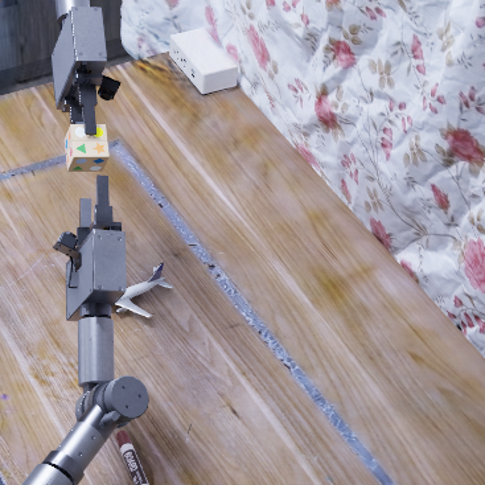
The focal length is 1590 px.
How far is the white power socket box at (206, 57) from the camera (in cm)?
290.3
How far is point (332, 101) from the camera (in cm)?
251.2
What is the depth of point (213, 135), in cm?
277.9
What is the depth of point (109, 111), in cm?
282.9
